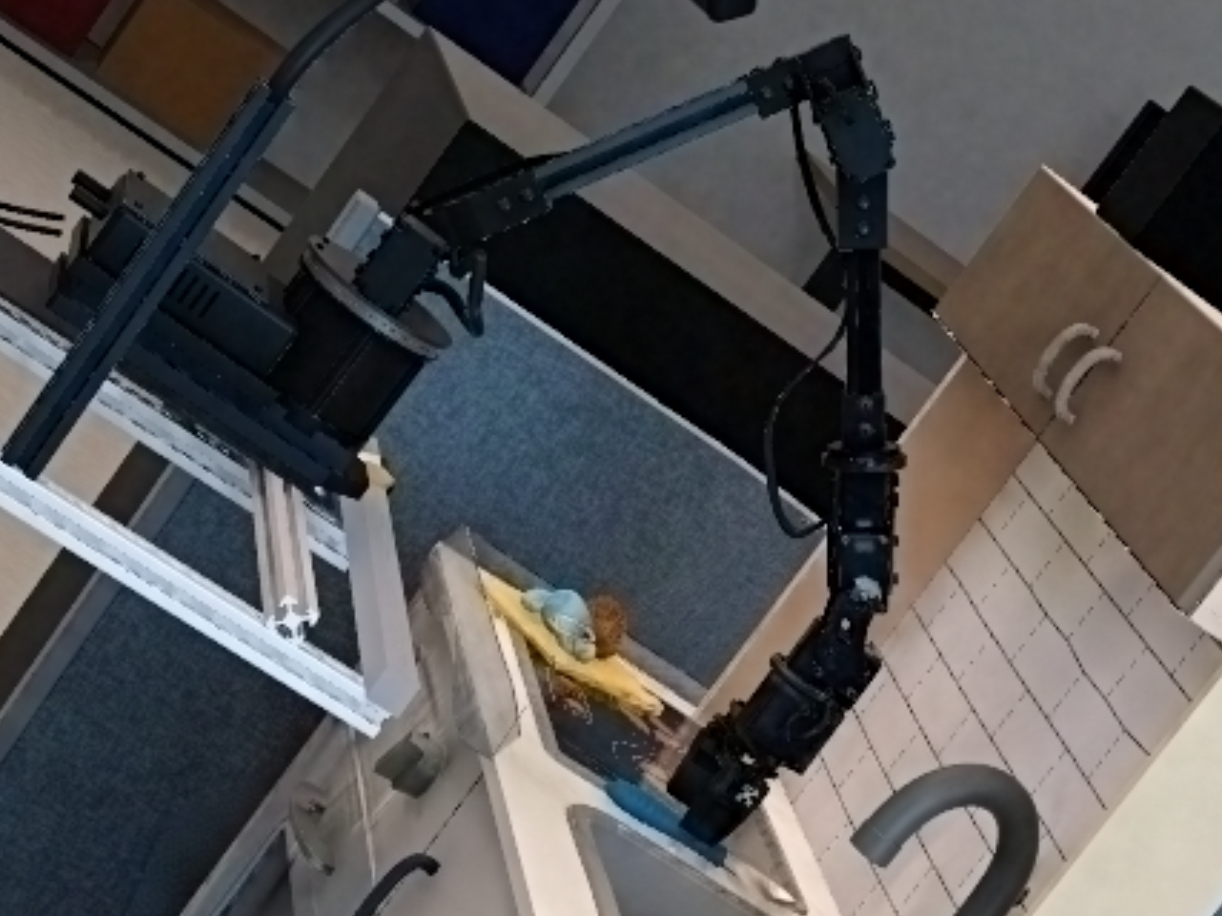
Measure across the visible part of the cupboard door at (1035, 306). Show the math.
Real size ≈ 11.6 cm
Endpoints: (984, 374), (1102, 220)
Apparent size = √((1102 − 984)² + (374 − 220)²) = 194 px
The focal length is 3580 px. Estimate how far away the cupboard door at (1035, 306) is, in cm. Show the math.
Distance from the camera = focal length × real size ÷ apparent size = 3580 × 11.6 ÷ 194 = 214.1 cm
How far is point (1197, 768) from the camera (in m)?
1.797
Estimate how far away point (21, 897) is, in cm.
254.0
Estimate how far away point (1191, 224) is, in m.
2.083
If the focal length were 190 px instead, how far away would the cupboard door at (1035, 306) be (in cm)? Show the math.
Distance from the camera = focal length × real size ÷ apparent size = 190 × 11.6 ÷ 194 = 11.4 cm
